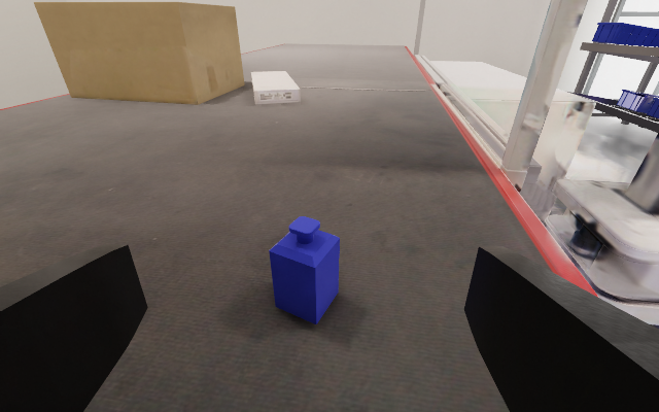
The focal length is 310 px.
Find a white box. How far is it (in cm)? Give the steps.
Pixel: (287, 91)
Endpoints: (253, 88), (297, 86)
Size in pixels = √((297 - 253)² + (88 - 86)²) = 44 px
Actual size ≈ 14.5 cm
Depth = focal length · actual size / size in pixels = 310 · 14.5 / 44 = 102.2 cm
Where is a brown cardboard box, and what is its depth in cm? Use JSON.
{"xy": [182, 46], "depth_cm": 93.3}
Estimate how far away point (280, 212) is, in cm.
45.2
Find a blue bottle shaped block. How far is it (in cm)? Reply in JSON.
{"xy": [298, 261], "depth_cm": 25.6}
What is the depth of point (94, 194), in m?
0.497
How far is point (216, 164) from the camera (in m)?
0.602
